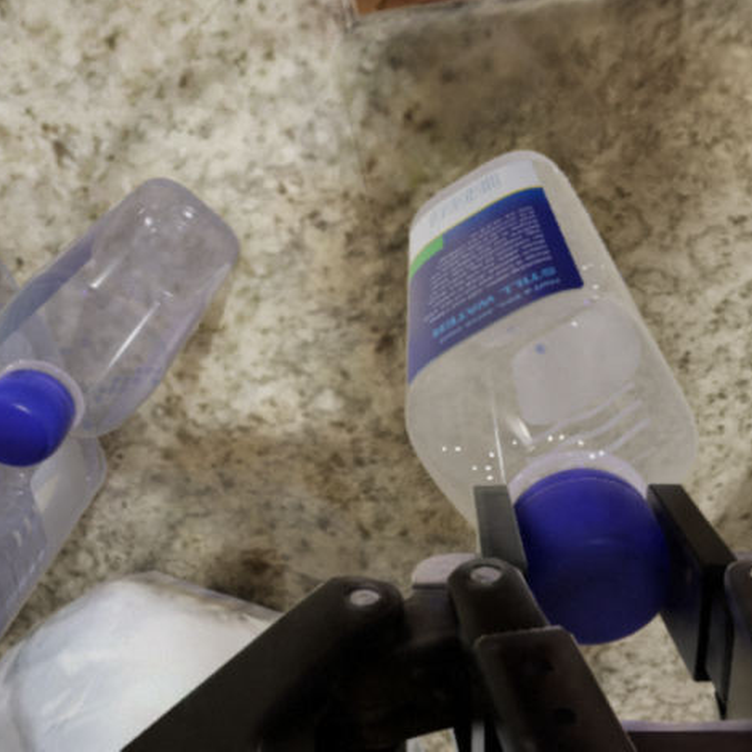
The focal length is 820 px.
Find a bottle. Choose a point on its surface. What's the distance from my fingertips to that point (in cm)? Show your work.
Where the fingertips would meet: at (575, 528), depth ≈ 17.1 cm
Bottle: at (121, 299), depth ≈ 31.2 cm
Ahead = object depth - fingertip depth = 31.2 - 17.1 = 14.1 cm
Right of the fingertips ≈ -15.1 cm
Down from the fingertips ≈ -6.0 cm
Distance = sqrt(ahead^2 + right^2 + down^2) = sqrt(14.1^2 + (-15.1)^2 + (-6.0)^2) = 21.5 cm
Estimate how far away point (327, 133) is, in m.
0.399
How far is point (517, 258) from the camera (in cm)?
20.5
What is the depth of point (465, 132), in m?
0.397
